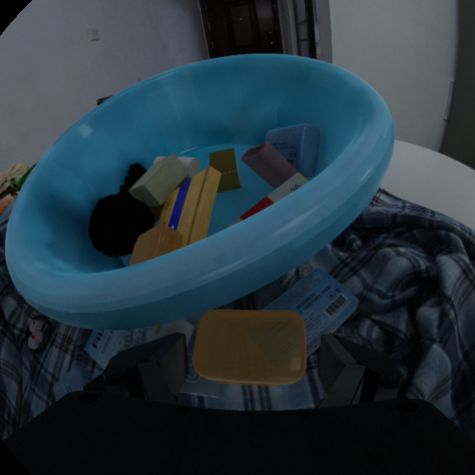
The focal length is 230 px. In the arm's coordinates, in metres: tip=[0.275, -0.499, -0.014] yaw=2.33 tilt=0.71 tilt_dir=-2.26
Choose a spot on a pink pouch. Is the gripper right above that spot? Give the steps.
Pink pouch: pixel (259, 162)
Going straight down, the gripper lands at: (255, 355)
Offset right in the picture: about 0.009 m
Offset up in the picture: about 0.128 m
Picture right, in the arm's axes = (cos(yaw), sin(yaw)) = (cos(2.33), sin(2.33)) = (-0.688, 0.725)
Picture up, in the arm's axes = (-sin(yaw), cos(yaw)) = (-0.725, -0.688)
Move = offset right * picture right + offset up * picture up = 0.009 * (-0.688, 0.725) + 0.128 * (-0.725, -0.688) = (-0.099, -0.082) m
Goal = tip + move = (0.275, -0.499) + (-0.099, -0.082) = (0.176, -0.581) m
Length of the move = sqrt((-0.099)^2 + (-0.082)^2) = 0.129 m
Lined up (within 0.02 m)? 0.129 >= 0.02, so no
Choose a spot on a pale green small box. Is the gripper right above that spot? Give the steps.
Pale green small box: pixel (159, 186)
Going straight down, the gripper lands at: (255, 355)
Offset right in the picture: about -0.083 m
Offset up in the picture: about 0.129 m
Picture right, in the arm's axes = (cos(yaw), sin(yaw)) = (cos(2.33), sin(2.33)) = (-0.688, 0.725)
Picture up, in the arm's axes = (-sin(yaw), cos(yaw)) = (-0.725, -0.688)
Move = offset right * picture right + offset up * picture up = -0.083 * (-0.688, 0.725) + 0.129 * (-0.725, -0.688) = (-0.036, -0.149) m
Goal = tip + move = (0.275, -0.499) + (-0.036, -0.149) = (0.239, -0.648) m
Length of the move = sqrt((-0.036)^2 + (-0.149)^2) = 0.153 m
Lined up (within 0.02 m)? 0.153 >= 0.02, so no
